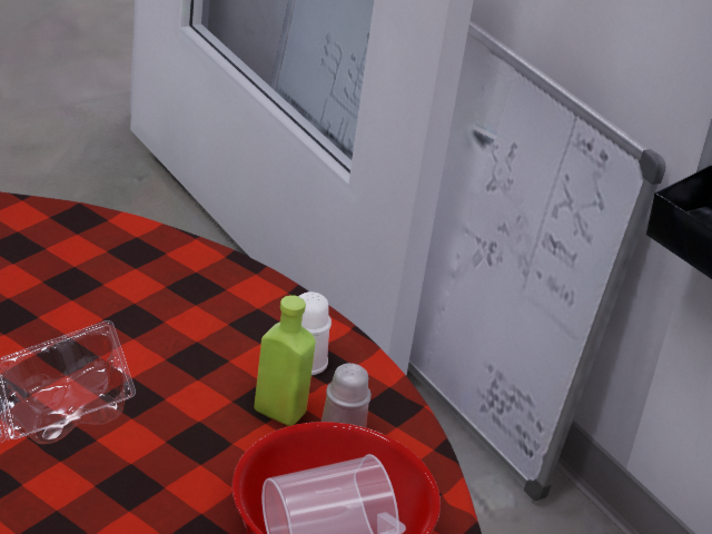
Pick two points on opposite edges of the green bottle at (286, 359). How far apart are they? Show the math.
Actual size ≈ 4.6 cm
Edges: (259, 356), (312, 363)
Apparent size = sqrt((312 - 259)^2 + (363 - 356)^2) = 53 px
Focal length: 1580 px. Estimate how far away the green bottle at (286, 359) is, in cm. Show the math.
Depth = focal length * actual size / apparent size = 1580 * 4.6 / 53 = 137.1 cm
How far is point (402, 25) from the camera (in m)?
2.279
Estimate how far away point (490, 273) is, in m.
2.441
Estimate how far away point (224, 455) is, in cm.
134.0
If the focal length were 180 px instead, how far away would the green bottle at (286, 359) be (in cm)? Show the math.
Depth = focal length * actual size / apparent size = 180 * 4.6 / 53 = 15.6 cm
